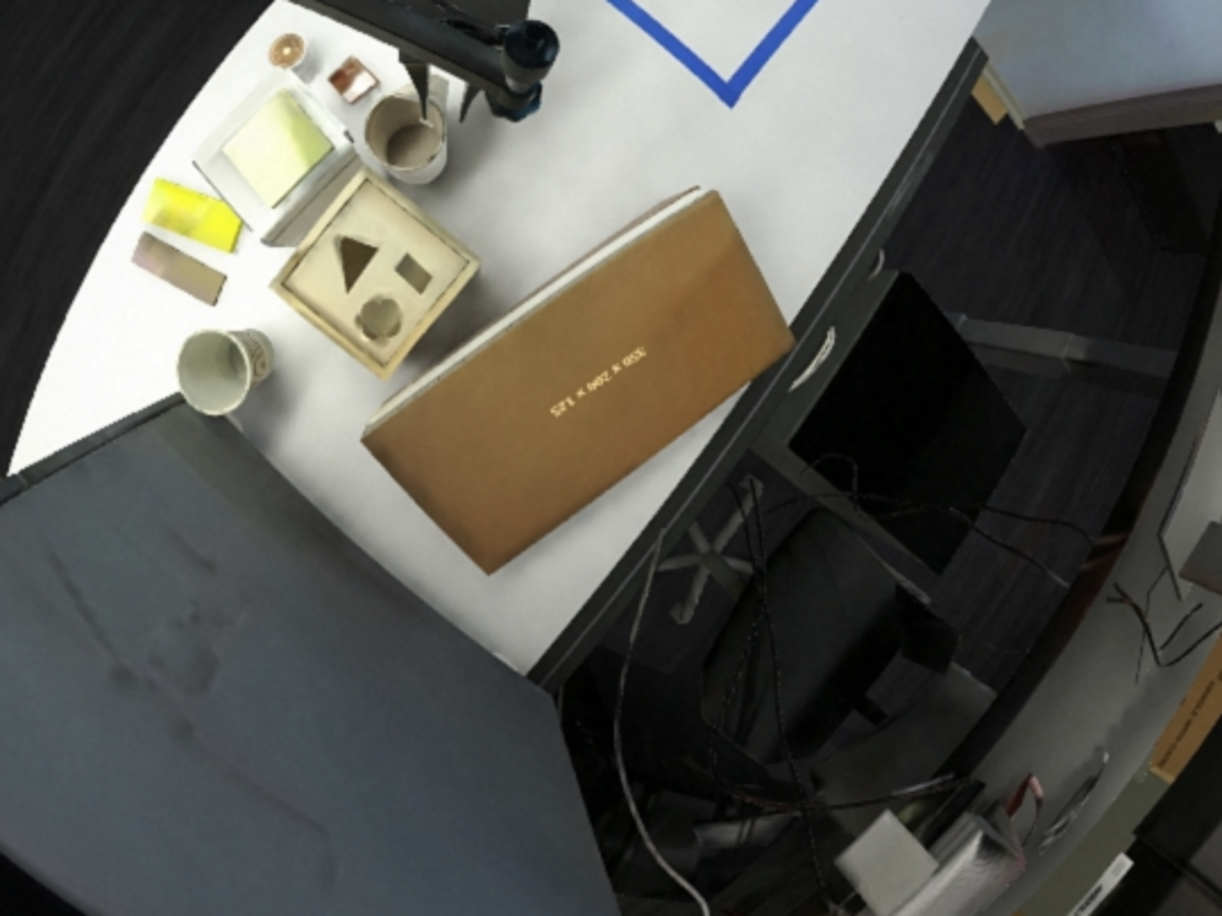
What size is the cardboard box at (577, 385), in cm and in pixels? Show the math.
Real span ~ 39.9 cm
Edge pixels: (416, 503), (752, 258)
Span in the image = sqrt((752 - 416)**2 + (503 - 258)**2) = 416 px
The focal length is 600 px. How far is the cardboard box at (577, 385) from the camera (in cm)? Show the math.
Depth = focal length * real span / span in the image = 600 * 39.9 / 416 = 57.5 cm
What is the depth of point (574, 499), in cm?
58.3
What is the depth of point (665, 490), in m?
0.751
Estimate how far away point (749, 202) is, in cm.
72.0
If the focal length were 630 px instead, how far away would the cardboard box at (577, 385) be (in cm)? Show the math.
Depth = focal length * real span / span in the image = 630 * 39.9 / 416 = 60.4 cm
